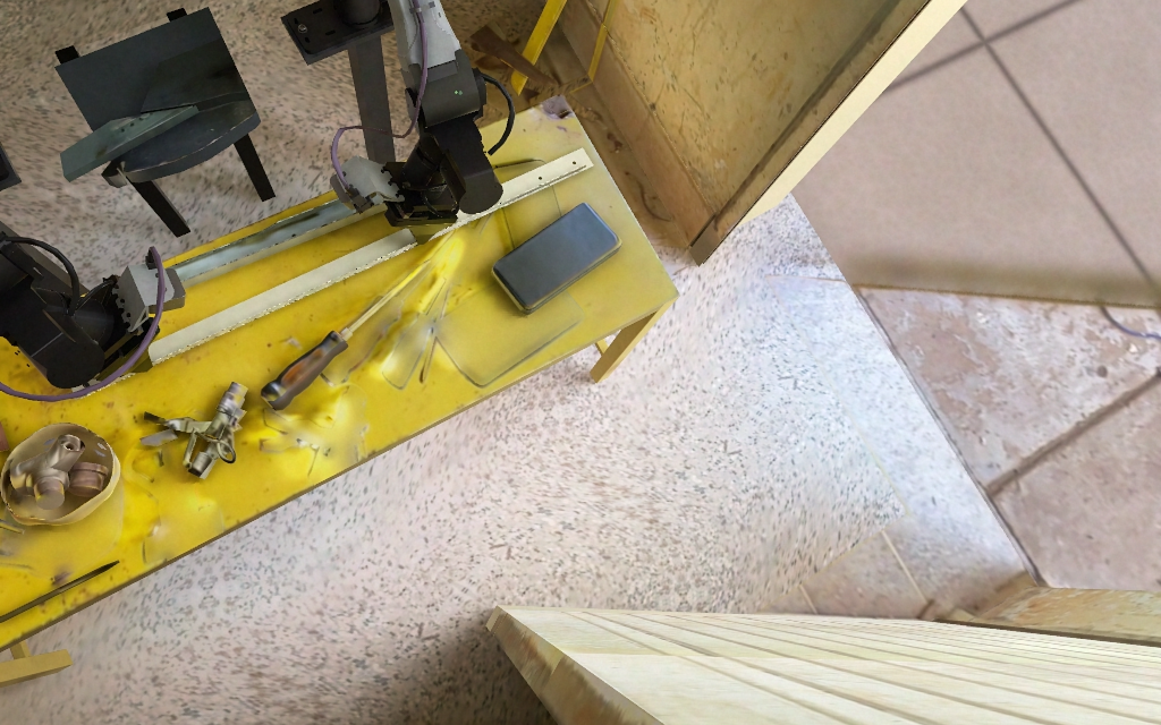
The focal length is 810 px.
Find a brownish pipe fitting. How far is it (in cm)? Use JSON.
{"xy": [82, 478], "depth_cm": 95.0}
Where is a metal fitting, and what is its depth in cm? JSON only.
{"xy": [227, 424], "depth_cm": 101.9}
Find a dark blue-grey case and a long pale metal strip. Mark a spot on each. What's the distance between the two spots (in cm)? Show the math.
Dark blue-grey case: at (549, 262), depth ≈ 113.2 cm
Long pale metal strip: at (322, 275), depth ≈ 109.9 cm
Difference across the image ≈ 30.7 cm
Depth difference = 113.2 - 109.9 = 3.3 cm
Distance = √(difference across the image² + depth difference²) = √(30.7² + 3.3²) = 30.9 cm
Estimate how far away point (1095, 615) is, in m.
1.45
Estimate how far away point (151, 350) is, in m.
1.04
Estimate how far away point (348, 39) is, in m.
1.19
